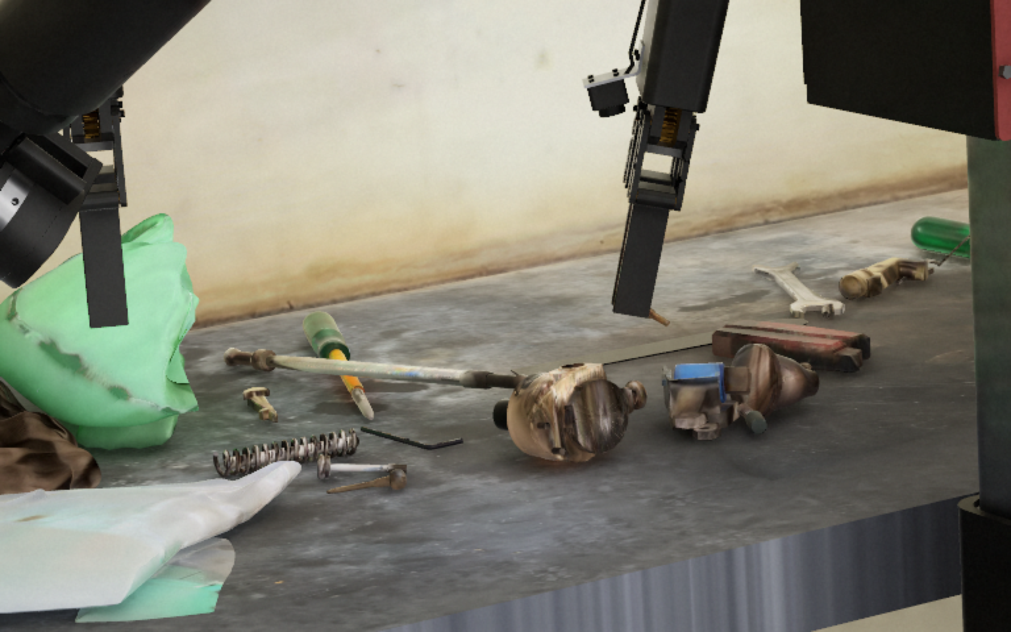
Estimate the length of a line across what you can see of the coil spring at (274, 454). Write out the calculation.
Physical size ≈ 9.4 cm
Opposite edges: (214, 465), (359, 440)
Size in the image = sqrt((359 - 214)^2 + (465 - 440)^2) = 147 px
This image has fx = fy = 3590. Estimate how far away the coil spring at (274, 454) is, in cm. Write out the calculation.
Depth = focal length * physical size / size in the image = 3590 * 9.4 / 147 = 229.6 cm
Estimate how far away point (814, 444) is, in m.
2.24
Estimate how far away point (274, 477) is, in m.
2.16
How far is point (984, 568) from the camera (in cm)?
193.7
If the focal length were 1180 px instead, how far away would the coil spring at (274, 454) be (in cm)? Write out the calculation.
Depth = focal length * physical size / size in the image = 1180 * 9.4 / 147 = 75.5 cm
